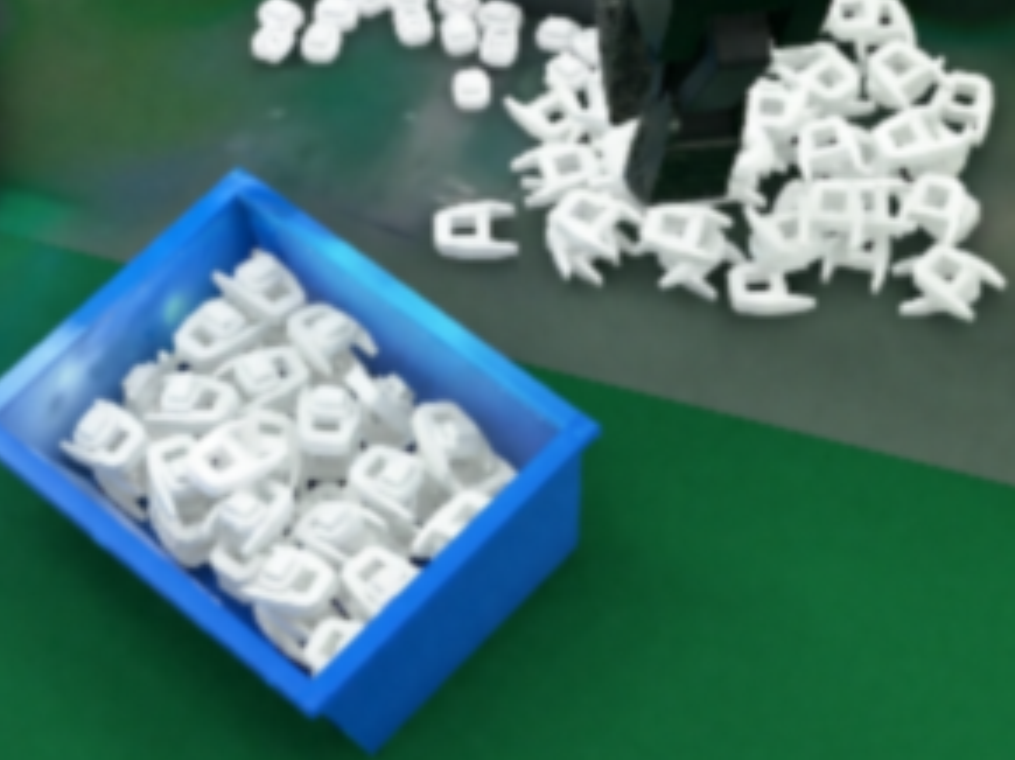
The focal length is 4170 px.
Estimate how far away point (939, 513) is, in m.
1.46
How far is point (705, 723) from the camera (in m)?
1.41
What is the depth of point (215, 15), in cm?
161.4
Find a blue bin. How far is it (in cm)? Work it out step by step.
Pixel: (470, 369)
Opposite edges: (105, 284), (507, 616)
Apparent size = sqrt((507 - 105)^2 + (616 - 284)^2) = 521 px
True size: about 18.4 cm
Distance from the camera = focal length * true size / apparent size = 4170 * 18.4 / 521 = 147.3 cm
